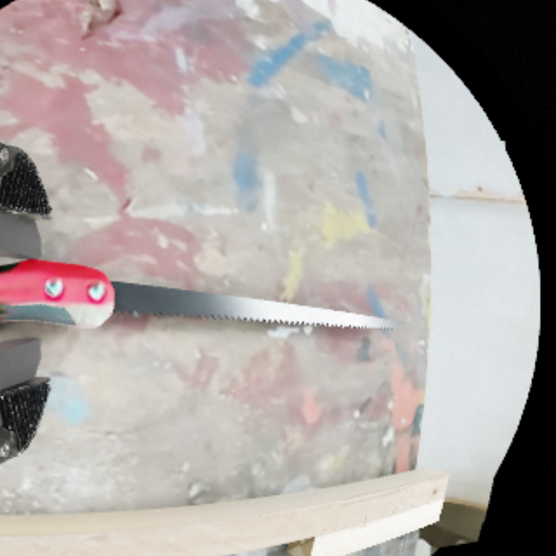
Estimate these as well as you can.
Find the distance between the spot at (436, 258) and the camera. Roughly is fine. I'd say 0.93 meters.
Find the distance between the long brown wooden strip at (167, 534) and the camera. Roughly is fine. I'd say 0.22 meters.
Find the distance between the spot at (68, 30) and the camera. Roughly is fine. I'd say 0.21 meters.
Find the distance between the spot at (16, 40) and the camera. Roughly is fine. I'd say 0.19 meters.
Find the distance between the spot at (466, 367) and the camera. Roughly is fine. I'd say 0.88 meters.
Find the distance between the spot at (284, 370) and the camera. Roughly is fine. I'd say 0.30 meters.
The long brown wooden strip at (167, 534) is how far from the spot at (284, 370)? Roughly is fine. Straight line: 0.13 meters.
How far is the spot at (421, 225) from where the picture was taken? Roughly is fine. It's roughly 0.40 meters from the lens.
